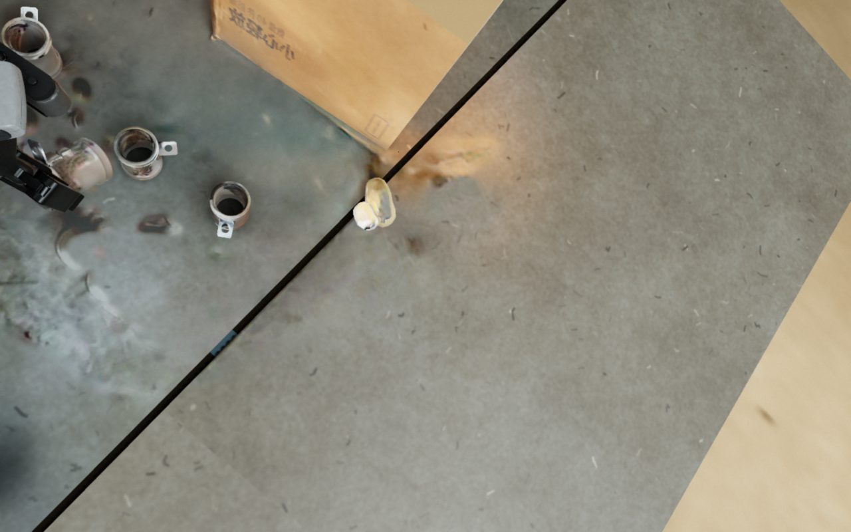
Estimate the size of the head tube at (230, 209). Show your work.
True size ≈ 8.2 cm
Edge pixels: (230, 180), (230, 237)
Apparent size = 237 - 180 = 57 px
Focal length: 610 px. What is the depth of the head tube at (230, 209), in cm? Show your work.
Depth = focal length * true size / apparent size = 610 * 8.2 / 57 = 87.8 cm
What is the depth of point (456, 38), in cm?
69.9
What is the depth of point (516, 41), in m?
1.17
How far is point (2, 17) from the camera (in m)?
0.90
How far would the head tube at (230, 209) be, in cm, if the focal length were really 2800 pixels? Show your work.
Depth = focal length * true size / apparent size = 2800 * 8.2 / 57 = 402.8 cm
